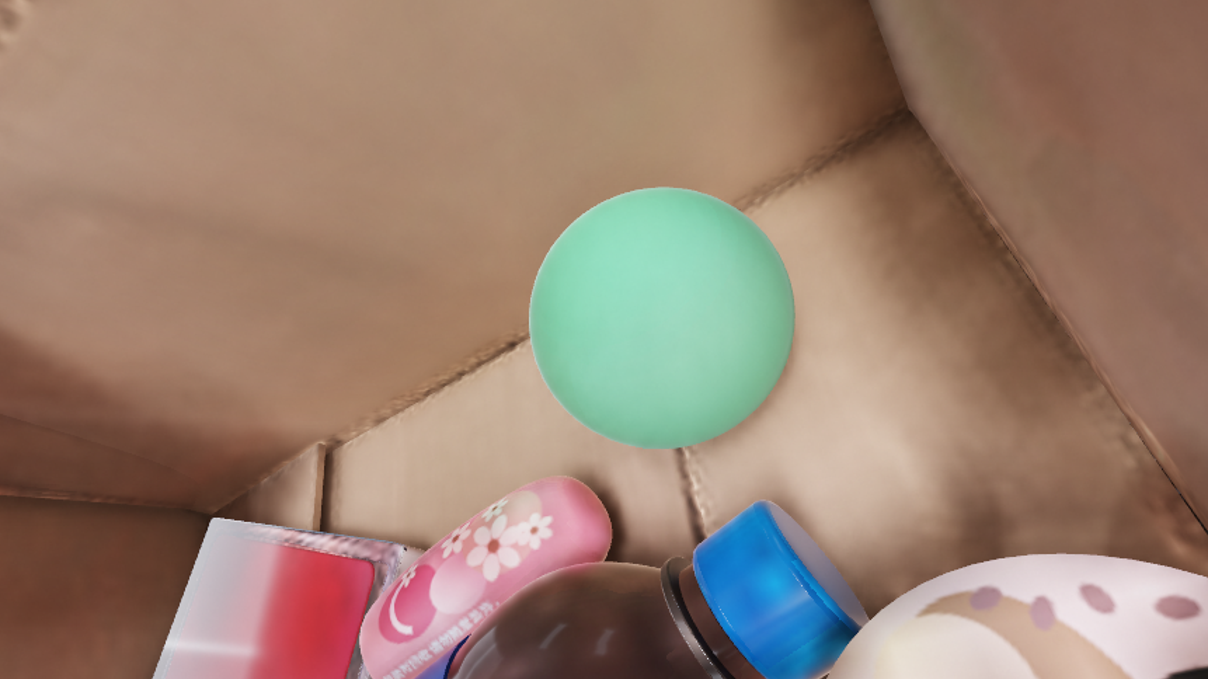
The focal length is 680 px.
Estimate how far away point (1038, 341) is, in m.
0.141
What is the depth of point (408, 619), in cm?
17.4
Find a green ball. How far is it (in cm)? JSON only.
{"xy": [648, 321], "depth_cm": 13.7}
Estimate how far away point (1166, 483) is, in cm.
12.1
